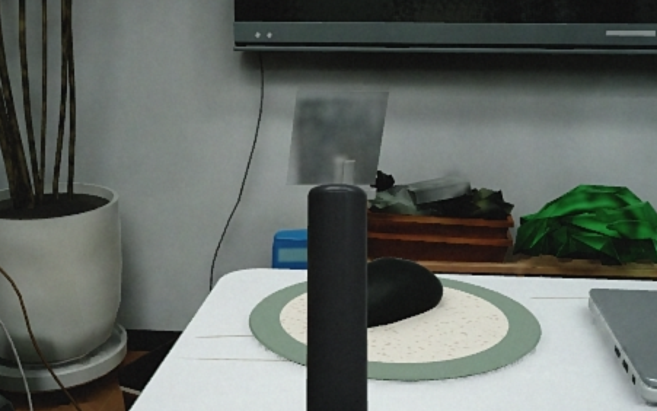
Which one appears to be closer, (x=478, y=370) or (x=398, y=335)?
(x=478, y=370)

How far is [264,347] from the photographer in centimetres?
60.1

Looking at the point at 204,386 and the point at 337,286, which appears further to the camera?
the point at 204,386

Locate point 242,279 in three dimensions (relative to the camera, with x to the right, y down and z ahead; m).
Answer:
(-0.075, 0.065, 0.749)

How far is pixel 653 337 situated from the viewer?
57.9 centimetres

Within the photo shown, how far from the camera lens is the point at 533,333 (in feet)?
2.044

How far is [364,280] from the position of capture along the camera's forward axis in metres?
0.079

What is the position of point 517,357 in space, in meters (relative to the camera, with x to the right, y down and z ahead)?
(0.128, 0.103, 0.581)

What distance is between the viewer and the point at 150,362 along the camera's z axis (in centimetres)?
194.7

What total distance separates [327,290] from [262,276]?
2.246 feet

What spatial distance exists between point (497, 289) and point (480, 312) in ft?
0.235

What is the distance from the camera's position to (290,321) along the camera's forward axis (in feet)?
2.102

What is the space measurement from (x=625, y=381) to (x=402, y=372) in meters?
0.143

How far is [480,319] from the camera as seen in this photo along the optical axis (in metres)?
0.647

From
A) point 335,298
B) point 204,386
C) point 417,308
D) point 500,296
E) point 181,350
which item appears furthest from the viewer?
point 500,296

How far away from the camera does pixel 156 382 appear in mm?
544

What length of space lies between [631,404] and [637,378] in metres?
0.019

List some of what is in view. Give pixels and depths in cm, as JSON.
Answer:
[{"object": "black pen", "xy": [335, 222], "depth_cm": 7.8}]
